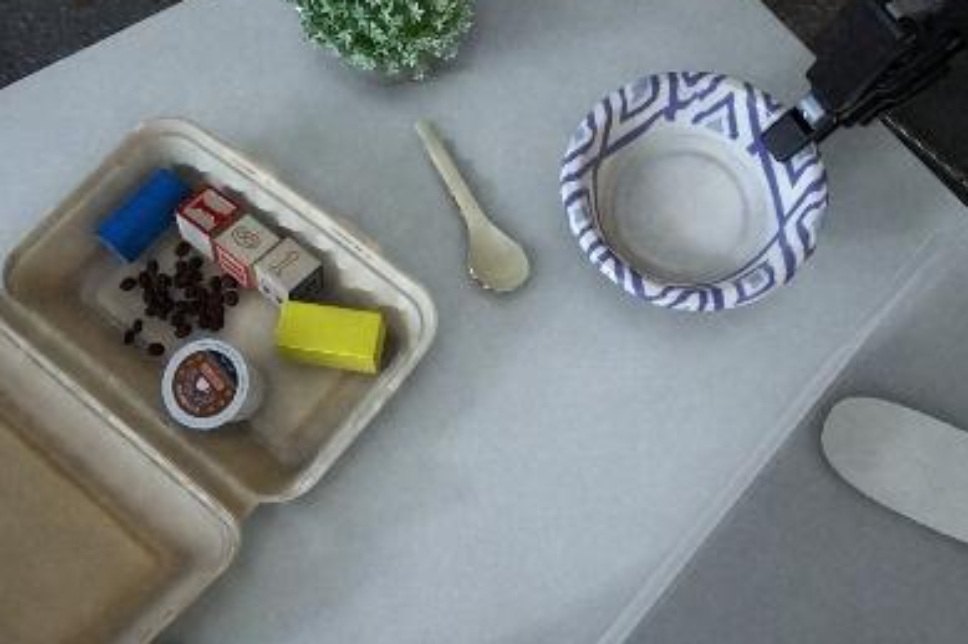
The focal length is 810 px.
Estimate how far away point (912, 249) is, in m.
0.548
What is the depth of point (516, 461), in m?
0.494
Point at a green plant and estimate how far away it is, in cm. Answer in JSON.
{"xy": [384, 28], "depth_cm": 50.7}
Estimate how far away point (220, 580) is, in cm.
46.7
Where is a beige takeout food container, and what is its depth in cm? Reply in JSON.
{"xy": [51, 508], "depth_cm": 43.5}
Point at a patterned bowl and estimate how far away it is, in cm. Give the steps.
Location: (698, 230)
Endpoints: (562, 191), (828, 191)
Size in the image = 828 - 562 = 266 px
Real size ~ 15.0 cm
Distance from the camera = focal length * real size / size in the image = 810 * 15.0 / 266 = 45.7 cm
